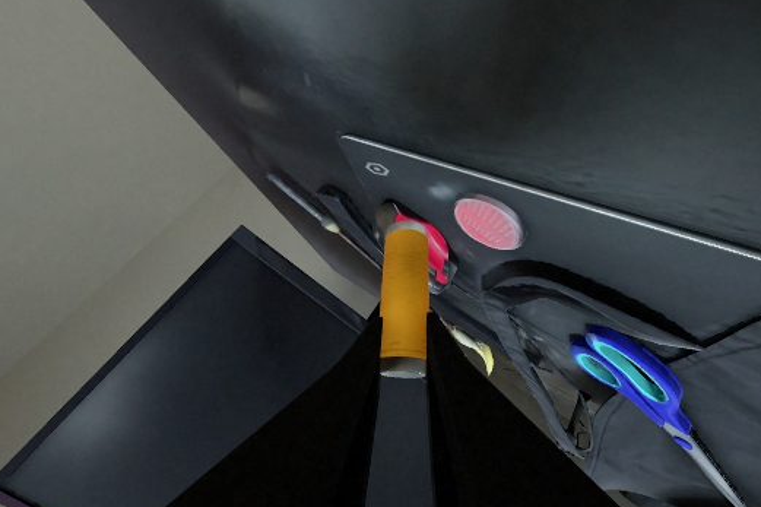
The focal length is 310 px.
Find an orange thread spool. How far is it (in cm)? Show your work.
Location: (402, 276)
Edge pixels: (404, 220), (404, 378)
Span in the image = 378 − 220 = 158 px
Actual span ≈ 5.9 cm
Distance = focal length × actual span / span in the image = 310 × 5.9 / 158 = 11.6 cm
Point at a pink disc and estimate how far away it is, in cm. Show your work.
Location: (494, 218)
Edge pixels: (453, 203), (525, 239)
Span in the image = √((525 − 453)² + (239 − 203)²) = 80 px
Actual span ≈ 5.4 cm
Distance = focal length × actual span / span in the image = 310 × 5.4 / 80 = 20.9 cm
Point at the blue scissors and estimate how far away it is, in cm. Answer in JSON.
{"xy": [663, 396], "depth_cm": 22.9}
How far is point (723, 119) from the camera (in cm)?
10.2
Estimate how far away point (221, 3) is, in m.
0.22
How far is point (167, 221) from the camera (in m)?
1.36
